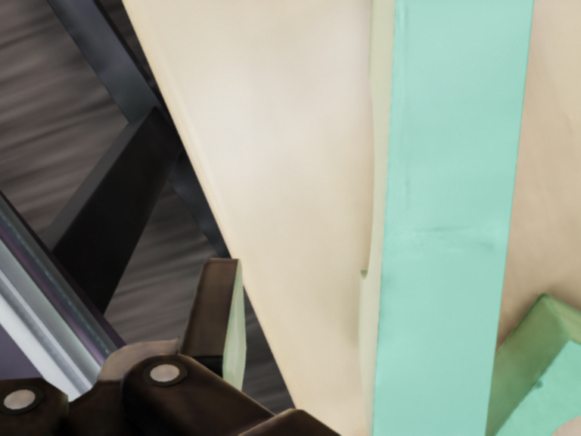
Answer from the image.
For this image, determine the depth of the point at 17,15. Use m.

1.32 m

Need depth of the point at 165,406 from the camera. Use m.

0.10 m

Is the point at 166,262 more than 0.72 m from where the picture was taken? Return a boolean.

True

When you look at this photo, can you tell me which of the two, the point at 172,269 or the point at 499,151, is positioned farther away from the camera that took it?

The point at 172,269

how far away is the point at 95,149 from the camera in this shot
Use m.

1.40 m

